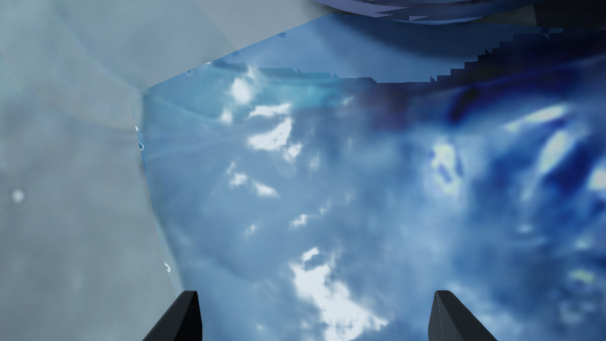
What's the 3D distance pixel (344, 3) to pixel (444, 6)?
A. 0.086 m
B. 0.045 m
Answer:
A. 0.086 m
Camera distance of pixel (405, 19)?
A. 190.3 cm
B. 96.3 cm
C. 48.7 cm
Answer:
C. 48.7 cm
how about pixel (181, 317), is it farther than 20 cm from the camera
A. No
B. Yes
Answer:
A. No
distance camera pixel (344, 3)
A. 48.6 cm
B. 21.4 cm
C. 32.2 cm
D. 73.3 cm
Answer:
A. 48.6 cm
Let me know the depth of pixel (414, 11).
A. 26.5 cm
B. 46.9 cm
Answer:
B. 46.9 cm
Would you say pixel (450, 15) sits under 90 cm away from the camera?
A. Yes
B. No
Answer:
A. Yes
